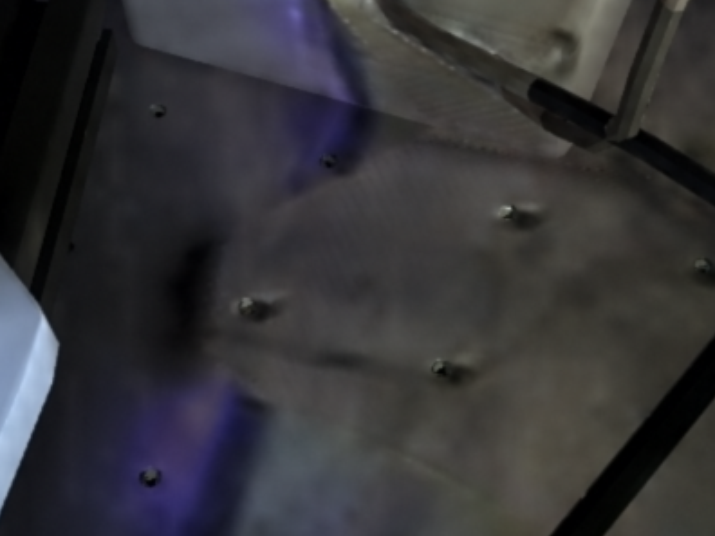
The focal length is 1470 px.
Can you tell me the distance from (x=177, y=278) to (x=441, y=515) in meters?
0.073

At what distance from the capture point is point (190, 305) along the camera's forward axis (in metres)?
0.286

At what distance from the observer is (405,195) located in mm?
302

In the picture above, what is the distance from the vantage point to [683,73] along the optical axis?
32.1 cm

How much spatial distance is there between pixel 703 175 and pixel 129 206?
5.13 inches

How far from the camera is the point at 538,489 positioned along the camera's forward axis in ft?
0.849

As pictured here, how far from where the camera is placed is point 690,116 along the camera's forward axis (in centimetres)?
31.3

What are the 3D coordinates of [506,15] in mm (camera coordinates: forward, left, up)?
(288, -29, 50)

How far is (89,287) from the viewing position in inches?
11.40

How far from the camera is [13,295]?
0.239 m

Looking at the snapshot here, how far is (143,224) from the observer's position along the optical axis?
0.981 ft

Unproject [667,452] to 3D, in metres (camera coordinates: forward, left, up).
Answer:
(0.211, -0.044, -0.026)

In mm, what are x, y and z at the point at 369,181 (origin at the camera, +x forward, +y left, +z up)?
(305, -2, 18)

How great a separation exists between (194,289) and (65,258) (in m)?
0.027

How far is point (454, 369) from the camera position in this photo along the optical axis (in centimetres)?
27.5
